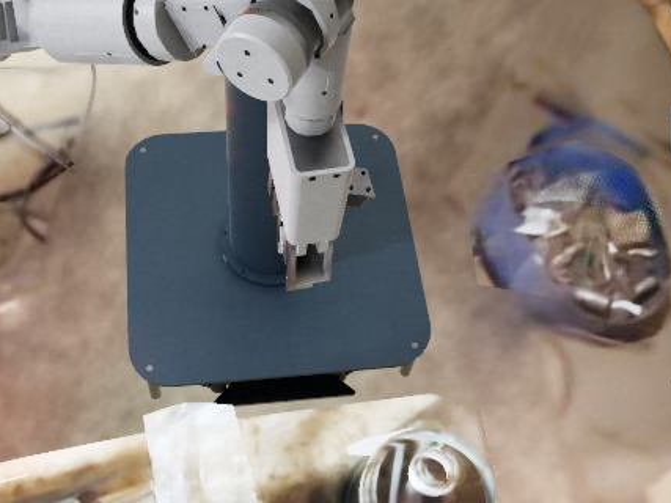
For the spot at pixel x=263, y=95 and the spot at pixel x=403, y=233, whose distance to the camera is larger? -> The spot at pixel x=403, y=233.
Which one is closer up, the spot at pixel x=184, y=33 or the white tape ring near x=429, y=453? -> The spot at pixel x=184, y=33.
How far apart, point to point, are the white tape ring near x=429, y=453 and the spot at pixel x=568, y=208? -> Around 1.14 metres.
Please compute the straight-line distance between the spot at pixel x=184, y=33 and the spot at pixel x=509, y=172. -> Around 1.45 metres.
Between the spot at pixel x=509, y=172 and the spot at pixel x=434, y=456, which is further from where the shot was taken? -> The spot at pixel x=509, y=172.
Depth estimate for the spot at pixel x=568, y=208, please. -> Around 1.93 metres.
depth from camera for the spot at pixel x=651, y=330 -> Around 1.93 metres.
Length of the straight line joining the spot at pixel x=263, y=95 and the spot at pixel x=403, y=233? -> Around 1.23 metres.
